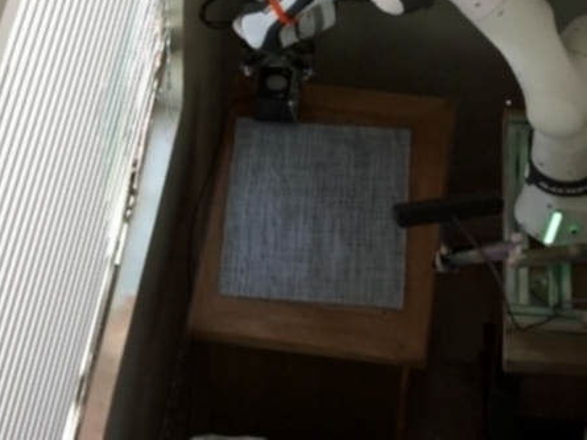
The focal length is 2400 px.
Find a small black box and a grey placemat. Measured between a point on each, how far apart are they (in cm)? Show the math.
Small black box: at (271, 97), depth ≈ 456.4 cm
Grey placemat: at (330, 235), depth ≈ 439.2 cm
Offset across the image ≈ 26.8 cm
Depth offset = 456.4 - 439.2 = 17.2 cm
Distance = √(offset across the image² + depth offset²) = √(26.8² + 17.2²) = 31.8 cm
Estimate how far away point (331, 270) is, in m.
4.332
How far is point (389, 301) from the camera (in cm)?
427.1
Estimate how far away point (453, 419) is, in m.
4.876
